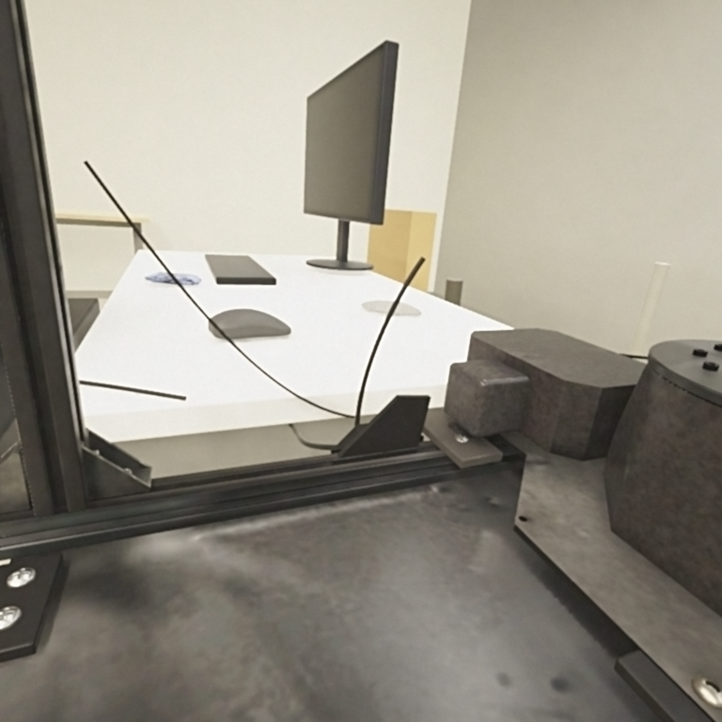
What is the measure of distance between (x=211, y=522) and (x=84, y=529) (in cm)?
5.7

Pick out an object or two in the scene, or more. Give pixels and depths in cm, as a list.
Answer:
- mouse (254, 321): 58.6 cm

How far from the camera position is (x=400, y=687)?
158 millimetres

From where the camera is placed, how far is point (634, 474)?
0.183 meters

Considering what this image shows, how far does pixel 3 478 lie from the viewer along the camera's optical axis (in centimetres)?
19.2

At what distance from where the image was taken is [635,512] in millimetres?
183

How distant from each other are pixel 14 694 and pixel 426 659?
0.463ft

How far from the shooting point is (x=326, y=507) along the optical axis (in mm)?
249

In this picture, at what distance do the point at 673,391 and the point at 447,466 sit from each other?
0.464ft

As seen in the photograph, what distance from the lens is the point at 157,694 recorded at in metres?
0.150

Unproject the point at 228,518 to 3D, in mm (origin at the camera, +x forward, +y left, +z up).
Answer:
(231, 69, -82)

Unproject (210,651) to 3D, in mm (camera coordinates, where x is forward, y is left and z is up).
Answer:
(165, 56, -108)

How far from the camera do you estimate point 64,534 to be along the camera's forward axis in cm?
20.6

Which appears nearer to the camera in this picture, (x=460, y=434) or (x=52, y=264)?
(x=52, y=264)

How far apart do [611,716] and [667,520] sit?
0.071 metres

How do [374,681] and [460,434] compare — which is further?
[460,434]

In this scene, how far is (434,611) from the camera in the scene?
0.189 m

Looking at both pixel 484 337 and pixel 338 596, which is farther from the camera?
pixel 484 337
